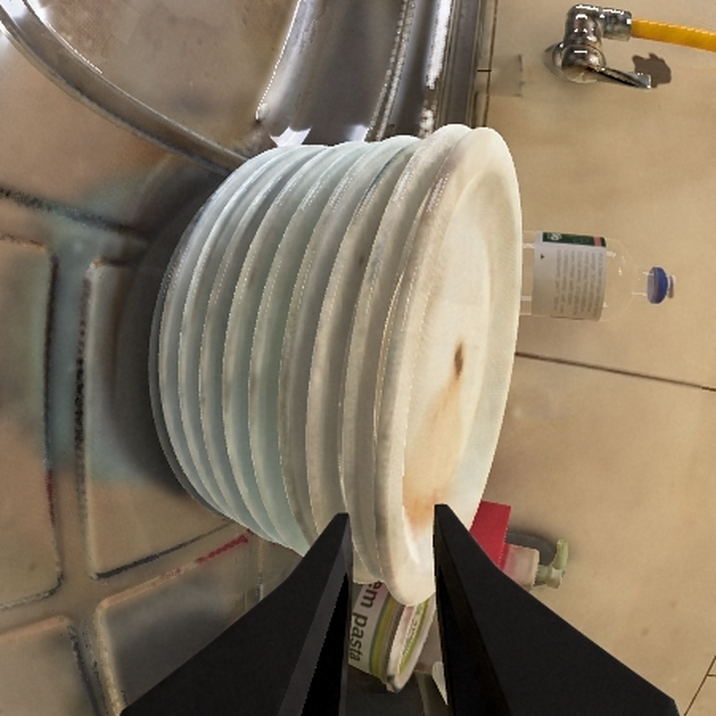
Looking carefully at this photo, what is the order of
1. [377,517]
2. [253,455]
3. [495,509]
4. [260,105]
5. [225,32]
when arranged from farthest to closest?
[260,105] > [225,32] > [495,509] > [253,455] > [377,517]

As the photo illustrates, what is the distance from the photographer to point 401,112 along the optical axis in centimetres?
37.6

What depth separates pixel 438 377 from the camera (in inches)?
6.86

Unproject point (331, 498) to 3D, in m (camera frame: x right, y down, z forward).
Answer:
(-0.008, 0.042, 0.138)

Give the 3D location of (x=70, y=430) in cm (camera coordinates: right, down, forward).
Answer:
(-11.2, 2.7, 16.0)

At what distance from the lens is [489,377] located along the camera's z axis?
0.857 feet

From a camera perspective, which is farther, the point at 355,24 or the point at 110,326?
the point at 355,24

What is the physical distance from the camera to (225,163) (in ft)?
0.706

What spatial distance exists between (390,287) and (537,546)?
1.226ft

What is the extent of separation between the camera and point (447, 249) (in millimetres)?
161

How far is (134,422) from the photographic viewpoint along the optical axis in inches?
7.42

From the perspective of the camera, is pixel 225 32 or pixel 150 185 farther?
pixel 225 32

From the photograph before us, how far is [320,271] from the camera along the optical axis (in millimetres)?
136

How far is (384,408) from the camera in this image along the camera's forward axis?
10.6 centimetres

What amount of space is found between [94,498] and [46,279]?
0.089 m

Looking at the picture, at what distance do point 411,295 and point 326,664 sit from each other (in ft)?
0.277

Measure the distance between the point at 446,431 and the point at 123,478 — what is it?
0.142m
